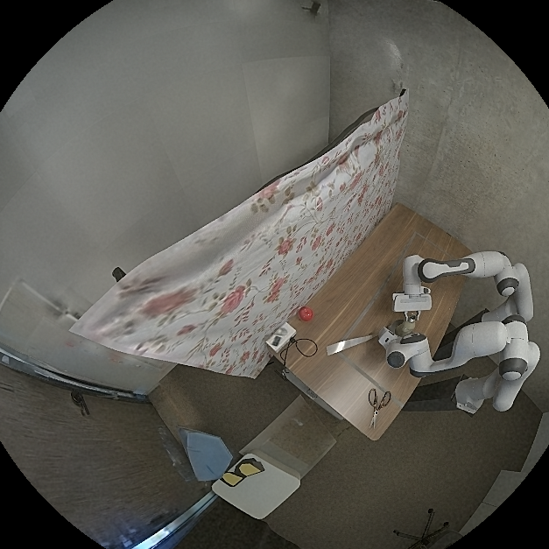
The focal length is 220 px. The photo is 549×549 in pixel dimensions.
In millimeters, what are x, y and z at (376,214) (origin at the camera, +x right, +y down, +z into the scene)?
(685, -406, 1335)

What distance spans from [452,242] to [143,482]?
8.604 ft

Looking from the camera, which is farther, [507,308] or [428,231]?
[428,231]

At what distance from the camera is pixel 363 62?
34.80 inches

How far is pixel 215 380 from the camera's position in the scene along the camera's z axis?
1.77 meters

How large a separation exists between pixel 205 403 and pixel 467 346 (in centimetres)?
192.2

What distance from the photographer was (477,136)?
0.71m

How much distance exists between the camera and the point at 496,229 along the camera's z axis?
93.6cm

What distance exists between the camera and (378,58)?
2.604ft

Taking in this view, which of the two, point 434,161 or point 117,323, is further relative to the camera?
point 434,161

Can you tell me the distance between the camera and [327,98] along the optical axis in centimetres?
127.5

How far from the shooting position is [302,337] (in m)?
1.05

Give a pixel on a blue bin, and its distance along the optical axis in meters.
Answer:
(212, 461), 1.066 meters

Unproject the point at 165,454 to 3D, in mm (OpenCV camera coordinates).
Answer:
(-843, 1378, 1145)

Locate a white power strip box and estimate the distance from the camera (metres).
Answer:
[276,344], 1.002 metres

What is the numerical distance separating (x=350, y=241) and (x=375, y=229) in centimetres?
36.3

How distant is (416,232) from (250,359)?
1.37m

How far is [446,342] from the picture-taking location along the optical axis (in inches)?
50.00

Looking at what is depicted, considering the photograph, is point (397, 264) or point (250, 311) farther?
point (397, 264)
